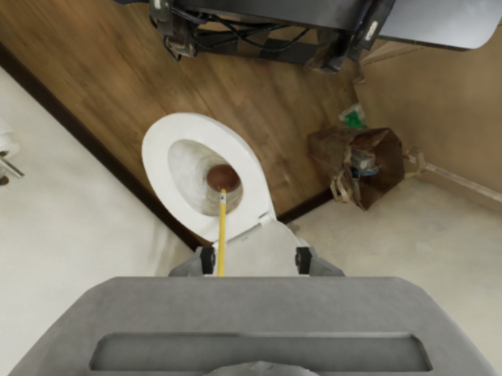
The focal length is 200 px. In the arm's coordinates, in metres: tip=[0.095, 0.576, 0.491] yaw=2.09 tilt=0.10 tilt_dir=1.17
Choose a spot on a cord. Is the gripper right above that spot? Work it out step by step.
Cord: at (230, 27)
Going straight down, the gripper lands at: (242, 144)
Gap right in the picture ≈ -0.020 m
Gap up in the picture ≈ 0.223 m
Picture right, in the arm's axes = (cos(yaw), sin(yaw)) = (cos(2.09), sin(2.09)) = (-0.496, 0.868)
Picture up, in the arm's axes = (-sin(yaw), cos(yaw)) = (-0.868, -0.496)
Move = gap right * picture right + gap up * picture up = -0.020 * (-0.496, 0.868) + 0.223 * (-0.868, -0.496) = (-0.184, -0.128) m
Target = tip + move = (0.095, 0.576) + (-0.184, -0.128) = (-0.089, 0.448) m
Distance to move = sqrt((-0.184)^2 + (-0.128)^2) = 0.224 m
Lined up (within 0.02 m)? 0.224 >= 0.02, so no
